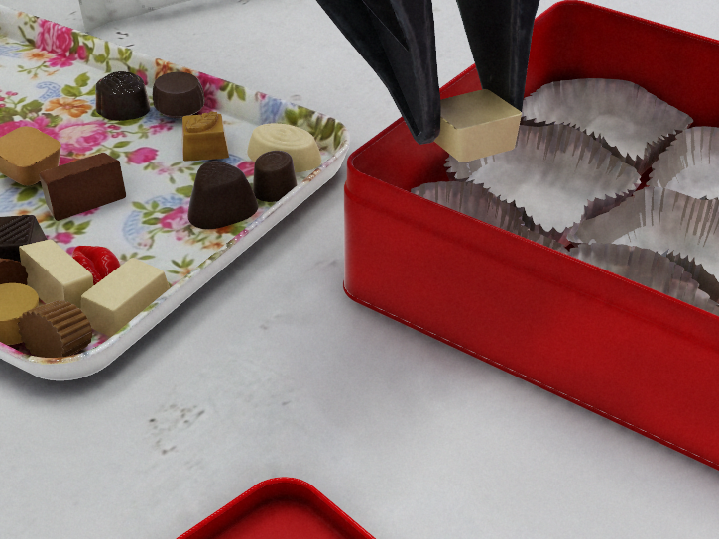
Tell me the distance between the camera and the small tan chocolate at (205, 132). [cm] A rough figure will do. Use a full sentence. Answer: From where the picture was taken, the small tan chocolate at (205, 132) is about 55 cm away.
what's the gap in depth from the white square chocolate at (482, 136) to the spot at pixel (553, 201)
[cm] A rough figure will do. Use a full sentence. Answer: The spot at pixel (553, 201) sits deeper in the scene than the white square chocolate at (482, 136), by 13 cm.
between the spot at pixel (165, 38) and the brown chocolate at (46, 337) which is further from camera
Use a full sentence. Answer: Of the spot at pixel (165, 38) and the brown chocolate at (46, 337), the more distant from the viewpoint is the spot at pixel (165, 38).
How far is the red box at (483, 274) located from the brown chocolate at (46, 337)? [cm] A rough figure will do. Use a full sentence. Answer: The direct distance between the red box at (483, 274) and the brown chocolate at (46, 337) works out to 17 cm.
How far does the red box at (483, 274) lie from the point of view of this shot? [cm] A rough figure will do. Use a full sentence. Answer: The red box at (483, 274) sits 43 cm from the camera.
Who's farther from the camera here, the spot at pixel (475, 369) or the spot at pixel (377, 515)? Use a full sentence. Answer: Checking the spot at pixel (475, 369) against the spot at pixel (377, 515), the farther from the camera turns out to be the spot at pixel (475, 369).
